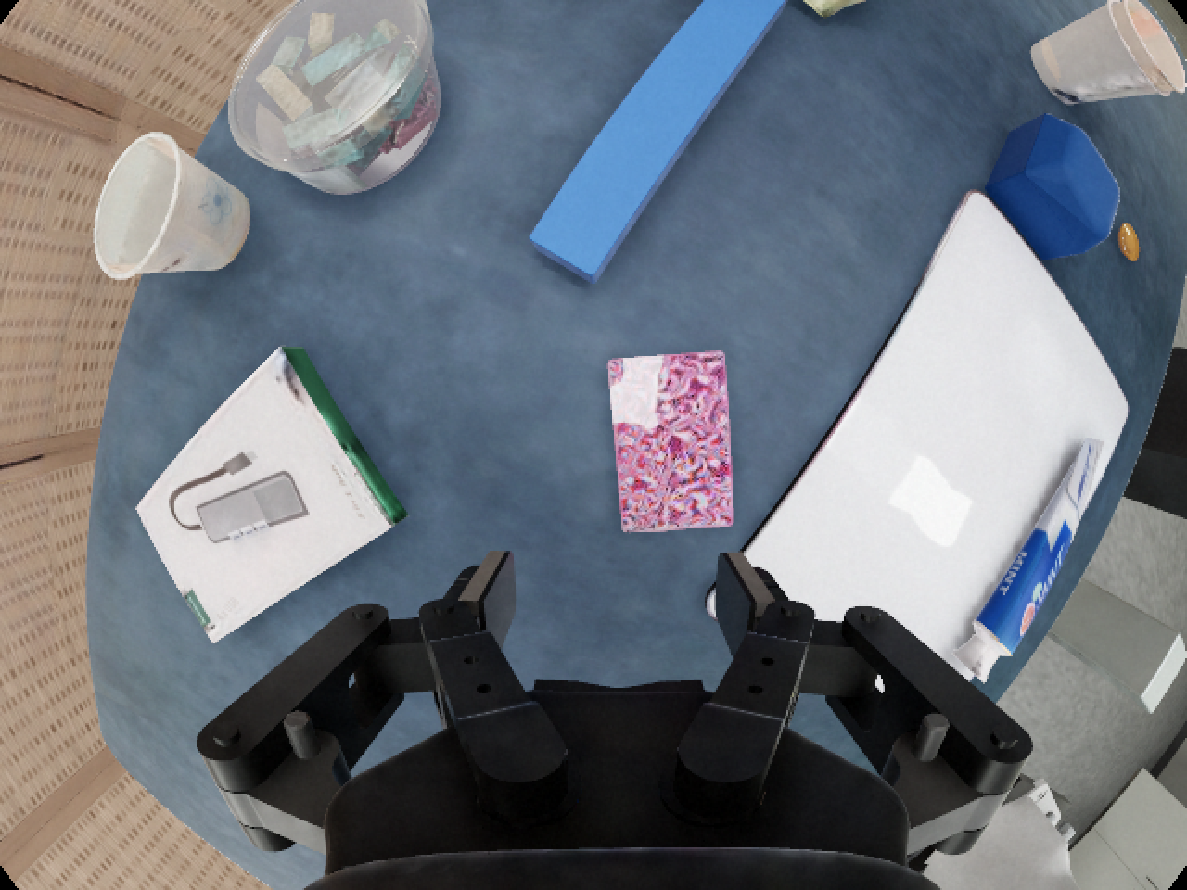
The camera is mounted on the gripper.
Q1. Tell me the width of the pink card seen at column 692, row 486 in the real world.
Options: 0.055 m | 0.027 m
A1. 0.055 m

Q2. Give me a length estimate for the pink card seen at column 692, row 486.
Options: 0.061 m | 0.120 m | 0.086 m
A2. 0.086 m

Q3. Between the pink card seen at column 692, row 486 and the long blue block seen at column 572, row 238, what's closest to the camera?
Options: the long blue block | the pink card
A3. the long blue block

